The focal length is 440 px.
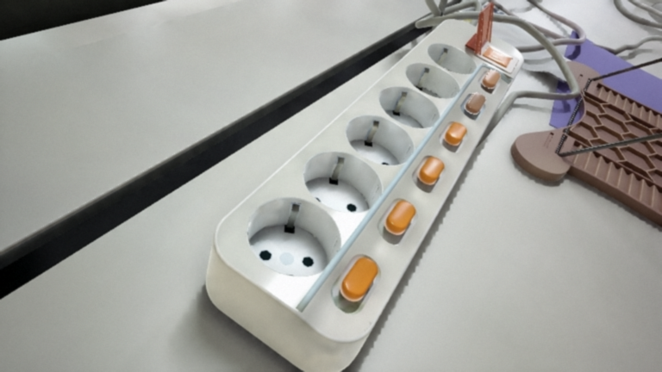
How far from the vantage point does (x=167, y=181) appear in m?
0.380

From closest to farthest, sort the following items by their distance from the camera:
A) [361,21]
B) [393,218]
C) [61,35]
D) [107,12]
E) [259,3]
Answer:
[393,218] < [61,35] < [107,12] < [259,3] < [361,21]

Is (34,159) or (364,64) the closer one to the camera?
(34,159)

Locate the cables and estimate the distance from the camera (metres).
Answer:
(571, 79), 0.427 metres

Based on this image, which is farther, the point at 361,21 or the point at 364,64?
the point at 364,64

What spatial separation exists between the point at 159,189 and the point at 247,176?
0.496 ft

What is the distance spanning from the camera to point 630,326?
246 millimetres

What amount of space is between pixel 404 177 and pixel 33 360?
17.3cm

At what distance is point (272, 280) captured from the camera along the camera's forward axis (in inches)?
6.47

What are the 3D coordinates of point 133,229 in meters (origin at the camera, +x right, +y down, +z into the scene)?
(-0.095, 0.021, 0.211)

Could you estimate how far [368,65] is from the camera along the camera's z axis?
624 mm

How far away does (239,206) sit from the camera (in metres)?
0.183

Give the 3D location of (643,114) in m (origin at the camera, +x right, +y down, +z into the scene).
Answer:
(0.315, -0.072, 0.444)

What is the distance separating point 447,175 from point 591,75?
34.6cm

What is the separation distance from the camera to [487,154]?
33.5 centimetres

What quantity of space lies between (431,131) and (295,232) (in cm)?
10.3

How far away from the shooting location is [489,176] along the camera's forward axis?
31.5 cm

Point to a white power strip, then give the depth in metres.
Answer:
(423, 129), 0.254 metres

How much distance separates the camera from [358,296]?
167 mm
